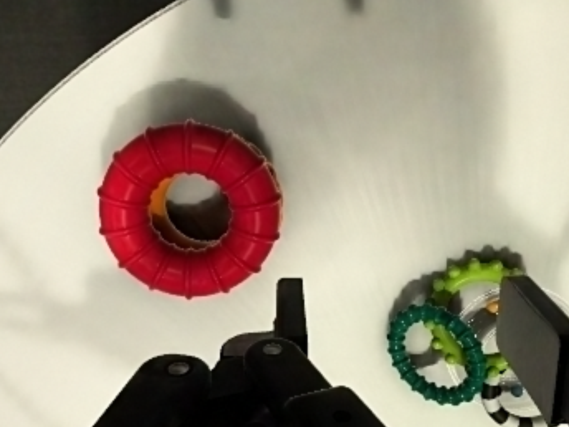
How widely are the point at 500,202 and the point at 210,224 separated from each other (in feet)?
0.56

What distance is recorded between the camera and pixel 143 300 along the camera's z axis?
37.5 centimetres

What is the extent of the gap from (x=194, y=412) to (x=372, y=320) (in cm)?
28.0

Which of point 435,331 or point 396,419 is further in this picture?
point 396,419

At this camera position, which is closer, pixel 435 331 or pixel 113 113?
pixel 113 113

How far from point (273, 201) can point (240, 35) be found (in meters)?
0.09

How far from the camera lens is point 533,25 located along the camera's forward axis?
1.087 feet

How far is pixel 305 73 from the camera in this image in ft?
1.10

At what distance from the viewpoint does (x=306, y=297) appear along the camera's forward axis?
37.7 cm

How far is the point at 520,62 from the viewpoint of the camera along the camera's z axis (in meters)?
0.34

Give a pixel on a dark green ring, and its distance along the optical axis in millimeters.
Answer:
[397,328], 371 millimeters

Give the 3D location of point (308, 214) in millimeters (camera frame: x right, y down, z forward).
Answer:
(14, 1, 361)

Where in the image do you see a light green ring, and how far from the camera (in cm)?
[437, 298], 36.6 cm

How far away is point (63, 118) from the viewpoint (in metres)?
0.34

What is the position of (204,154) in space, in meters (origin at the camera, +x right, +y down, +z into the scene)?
(-0.039, -0.028, 0.297)

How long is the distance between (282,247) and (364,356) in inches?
3.60

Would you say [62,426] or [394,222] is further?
[62,426]

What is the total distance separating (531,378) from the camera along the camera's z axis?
0.480 feet

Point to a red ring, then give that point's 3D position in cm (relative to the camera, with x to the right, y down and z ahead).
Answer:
(242,249), at (-2.2, 1.8, 31.3)

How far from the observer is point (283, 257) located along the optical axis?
369mm
